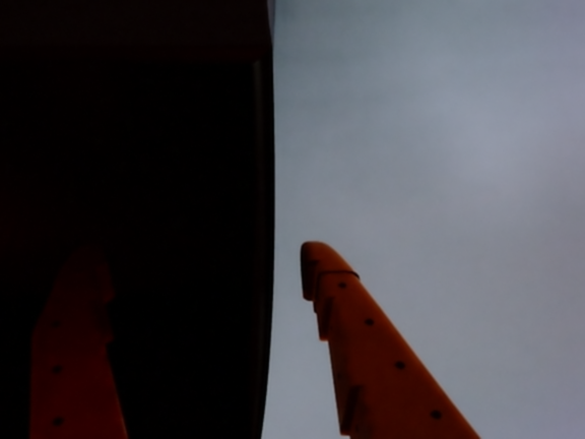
### Estimate the distance between the fingertips and point 500,7. (Unit: metres) Answer in JSON.
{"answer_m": 0.078}

### From the jaws, how far left or right is point 490,114? (Unit: metres) Answer in JSON. Use signs: + is right.
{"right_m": 0.064}

### How far ahead of the fingertips is point 490,114, measured along the gripper's pointing direction? (Unit: metres) Answer in JSON.
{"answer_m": 0.036}

